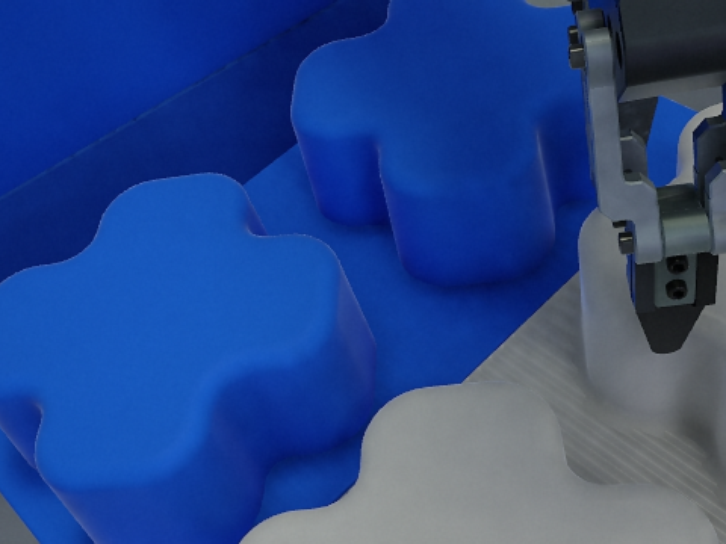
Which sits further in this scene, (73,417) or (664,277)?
(73,417)

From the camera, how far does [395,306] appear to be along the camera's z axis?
395mm

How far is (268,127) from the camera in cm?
54.9

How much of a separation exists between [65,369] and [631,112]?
0.656 feet

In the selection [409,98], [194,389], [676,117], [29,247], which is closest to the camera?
[194,389]

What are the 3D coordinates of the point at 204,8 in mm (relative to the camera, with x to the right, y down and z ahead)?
(-75, -125, 489)

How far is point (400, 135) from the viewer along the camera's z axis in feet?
1.236

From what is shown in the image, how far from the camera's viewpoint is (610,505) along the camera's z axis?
268 millimetres

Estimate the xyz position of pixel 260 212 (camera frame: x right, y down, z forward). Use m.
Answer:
(-0.044, -0.026, 0.444)

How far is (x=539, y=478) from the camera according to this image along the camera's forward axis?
27.7 cm

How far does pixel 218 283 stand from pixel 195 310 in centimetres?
1.3

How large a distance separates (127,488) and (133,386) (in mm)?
34

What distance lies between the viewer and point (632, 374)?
32.2 centimetres

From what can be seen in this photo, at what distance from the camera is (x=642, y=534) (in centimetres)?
26.1

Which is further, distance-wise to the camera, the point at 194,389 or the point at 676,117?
the point at 676,117

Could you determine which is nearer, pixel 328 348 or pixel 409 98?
pixel 328 348

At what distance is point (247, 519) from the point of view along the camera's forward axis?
1.124 feet

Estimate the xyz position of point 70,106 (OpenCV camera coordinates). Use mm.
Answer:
(-135, -76, 478)

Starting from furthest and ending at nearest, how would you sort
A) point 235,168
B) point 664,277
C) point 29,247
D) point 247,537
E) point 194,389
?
point 235,168
point 29,247
point 194,389
point 247,537
point 664,277

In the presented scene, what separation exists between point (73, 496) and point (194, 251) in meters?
0.093

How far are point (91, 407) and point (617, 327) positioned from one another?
16.5cm

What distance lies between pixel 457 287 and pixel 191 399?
12.1 cm

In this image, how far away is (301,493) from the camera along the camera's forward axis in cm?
35.0
